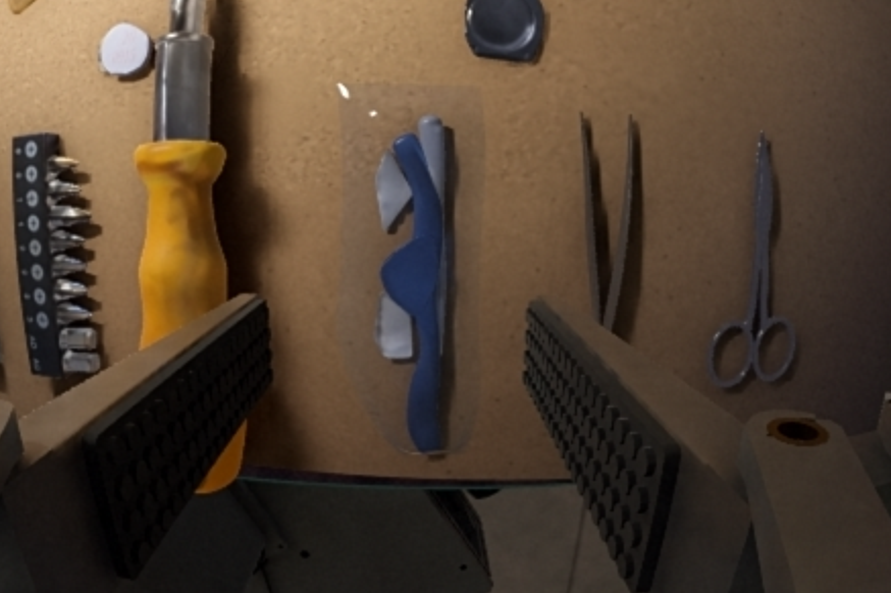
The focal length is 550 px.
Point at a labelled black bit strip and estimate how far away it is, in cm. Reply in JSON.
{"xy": [35, 186], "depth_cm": 15.7}
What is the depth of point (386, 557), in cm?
62.4
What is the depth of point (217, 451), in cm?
8.3
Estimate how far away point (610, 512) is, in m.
0.063
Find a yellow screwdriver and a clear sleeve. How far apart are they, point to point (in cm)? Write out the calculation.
Yellow screwdriver: pixel (180, 170), depth ≈ 14.0 cm
Clear sleeve: pixel (431, 166), depth ≈ 15.8 cm
Offset across the image ≈ 6.8 cm
Depth offset = 15.8 - 14.0 = 1.8 cm
Total distance = sqrt(offset across the image^2 + depth offset^2) = sqrt(6.8^2 + 1.8^2) = 7.0 cm
